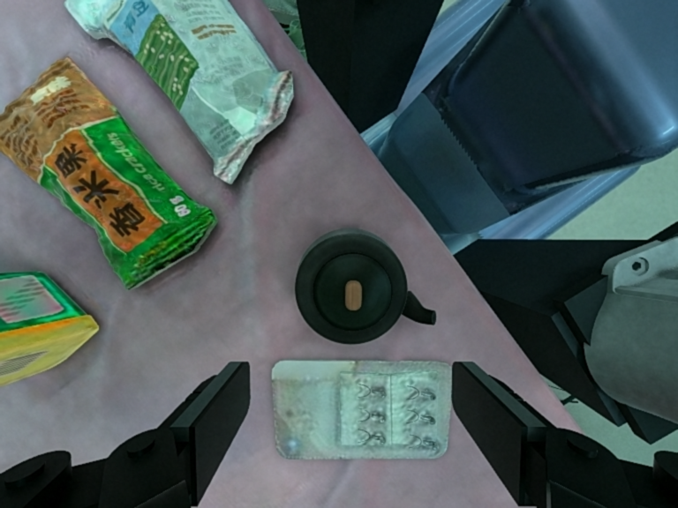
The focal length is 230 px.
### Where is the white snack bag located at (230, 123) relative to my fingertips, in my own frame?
9.7 cm left; 16.1 cm up; 10.3 cm forward

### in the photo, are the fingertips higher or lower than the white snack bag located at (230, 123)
lower

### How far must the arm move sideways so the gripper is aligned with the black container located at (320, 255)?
1.9 cm left

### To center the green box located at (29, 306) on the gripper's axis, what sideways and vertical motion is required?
26.7 cm left; 0.5 cm up

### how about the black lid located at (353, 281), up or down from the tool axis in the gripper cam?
up

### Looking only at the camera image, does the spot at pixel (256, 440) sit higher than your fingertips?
no

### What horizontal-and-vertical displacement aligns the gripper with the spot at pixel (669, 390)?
24.8 cm right; 5.4 cm down

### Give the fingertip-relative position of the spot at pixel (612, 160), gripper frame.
25.8 cm right; 13.9 cm up; 12.8 cm forward

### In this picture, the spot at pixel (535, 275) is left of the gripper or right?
right

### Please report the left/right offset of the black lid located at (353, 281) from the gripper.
0.5 cm right

